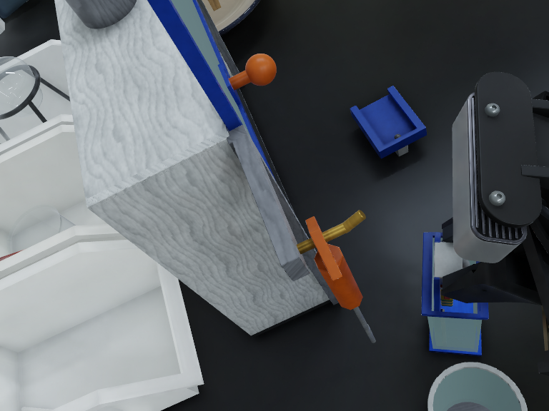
Query: I need to know: is the cupboard at (136, 80) over 0.2 metres from the camera?
Result: Yes.
Query: Tell me the distance from the viewpoint to the surface at (311, 23).
Result: Roughly 0.687 metres.
Query: Say whether the dark grey ring stand at (29, 97) sits closer to the lens than the surface at (299, 353) does.
Result: No.
Query: For this image, determine the depth of the surface at (186, 254).
Result: Roughly 0.343 metres.
Query: From the camera's point of view, is the blue lid at (393, 133) more than 1.2 metres away?
Result: No.
